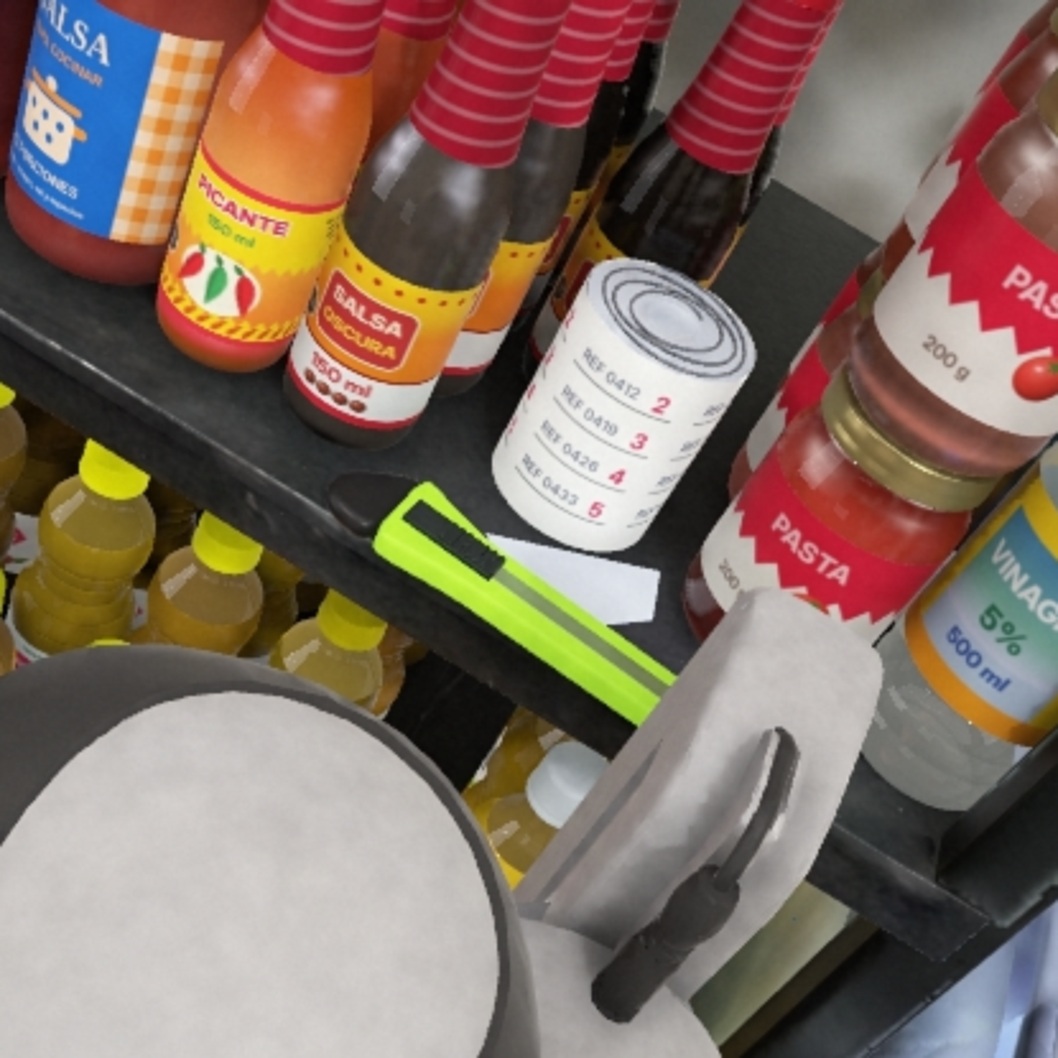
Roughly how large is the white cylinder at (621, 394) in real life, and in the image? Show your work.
Actual size ≈ 9.3 cm
Edge pixels: (534, 527), (695, 283)
Size in pixels = sqrt((695 - 534)^2 + (527 - 283)^2) = 292 px
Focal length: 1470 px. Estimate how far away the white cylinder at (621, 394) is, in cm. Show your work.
Distance = focal length * actual size / size in pixels = 1470 * 9.3 / 292 = 46.8 cm
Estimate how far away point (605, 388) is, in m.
0.44
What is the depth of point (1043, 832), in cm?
41.6
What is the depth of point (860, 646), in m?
0.33
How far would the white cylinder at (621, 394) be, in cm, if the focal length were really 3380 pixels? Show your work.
Distance = focal length * actual size / size in pixels = 3380 * 9.3 / 292 = 107.7 cm
